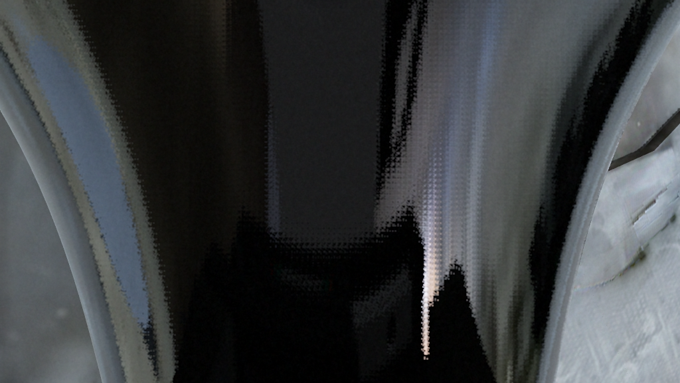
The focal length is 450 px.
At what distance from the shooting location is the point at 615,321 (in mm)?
307

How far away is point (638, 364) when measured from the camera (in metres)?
0.320

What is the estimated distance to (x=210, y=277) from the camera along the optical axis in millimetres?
40

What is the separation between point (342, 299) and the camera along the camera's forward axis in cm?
3.9

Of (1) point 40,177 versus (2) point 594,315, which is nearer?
(1) point 40,177

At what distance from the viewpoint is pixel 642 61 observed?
43 millimetres

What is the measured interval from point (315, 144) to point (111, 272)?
1.03 inches

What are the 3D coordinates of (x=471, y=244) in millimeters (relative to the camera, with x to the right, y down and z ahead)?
(12, 5, 40)

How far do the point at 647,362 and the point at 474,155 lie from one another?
1.234 ft

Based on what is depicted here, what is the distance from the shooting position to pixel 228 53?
3.1 centimetres

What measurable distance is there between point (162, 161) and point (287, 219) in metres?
0.011

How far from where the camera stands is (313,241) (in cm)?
3.7

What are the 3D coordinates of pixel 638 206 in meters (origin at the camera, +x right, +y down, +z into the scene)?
(0.202, 0.010, 0.307)

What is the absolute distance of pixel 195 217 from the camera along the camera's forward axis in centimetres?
3.8

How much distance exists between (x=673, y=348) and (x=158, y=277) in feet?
1.333

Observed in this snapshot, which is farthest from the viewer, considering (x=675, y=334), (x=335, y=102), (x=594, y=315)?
(x=675, y=334)

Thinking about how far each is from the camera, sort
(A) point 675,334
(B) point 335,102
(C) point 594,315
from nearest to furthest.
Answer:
(B) point 335,102
(C) point 594,315
(A) point 675,334

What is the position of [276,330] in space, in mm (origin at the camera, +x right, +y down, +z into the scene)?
(-6, 12, 41)

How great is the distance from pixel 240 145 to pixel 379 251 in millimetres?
14

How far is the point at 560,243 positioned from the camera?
0.156 ft

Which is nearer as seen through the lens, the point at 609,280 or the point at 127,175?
the point at 127,175

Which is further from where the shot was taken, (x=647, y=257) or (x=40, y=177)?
(x=647, y=257)

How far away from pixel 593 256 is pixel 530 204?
0.295 m
